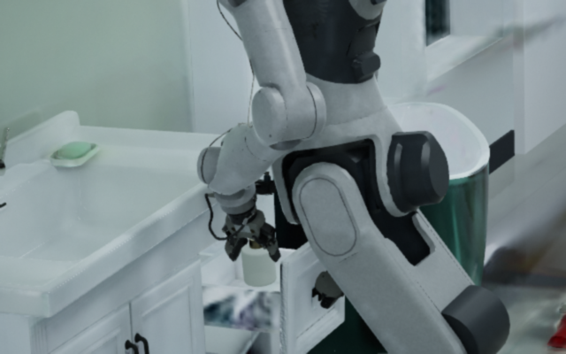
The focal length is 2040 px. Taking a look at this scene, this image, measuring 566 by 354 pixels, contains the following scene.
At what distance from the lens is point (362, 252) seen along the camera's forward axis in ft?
12.894

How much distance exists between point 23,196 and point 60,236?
140mm

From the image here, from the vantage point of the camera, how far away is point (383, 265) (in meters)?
3.919

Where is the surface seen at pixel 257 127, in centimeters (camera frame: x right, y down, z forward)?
(-4.5, -8.8, 366.3)

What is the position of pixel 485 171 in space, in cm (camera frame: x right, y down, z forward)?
(49.7, -1.4, 500.2)

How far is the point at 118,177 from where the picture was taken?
169.43 inches

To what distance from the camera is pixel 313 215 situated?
3949 millimetres

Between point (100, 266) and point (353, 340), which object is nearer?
point (100, 266)

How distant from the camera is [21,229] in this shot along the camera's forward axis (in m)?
4.133

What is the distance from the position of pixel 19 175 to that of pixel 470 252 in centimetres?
121.8

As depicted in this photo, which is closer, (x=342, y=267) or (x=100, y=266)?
(x=100, y=266)

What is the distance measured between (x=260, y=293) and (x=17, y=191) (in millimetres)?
539

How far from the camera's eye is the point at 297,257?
13.264ft

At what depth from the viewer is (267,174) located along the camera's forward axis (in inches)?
161.08

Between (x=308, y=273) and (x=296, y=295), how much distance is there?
67 millimetres

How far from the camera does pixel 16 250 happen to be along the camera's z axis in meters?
4.106

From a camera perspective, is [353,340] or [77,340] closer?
[77,340]
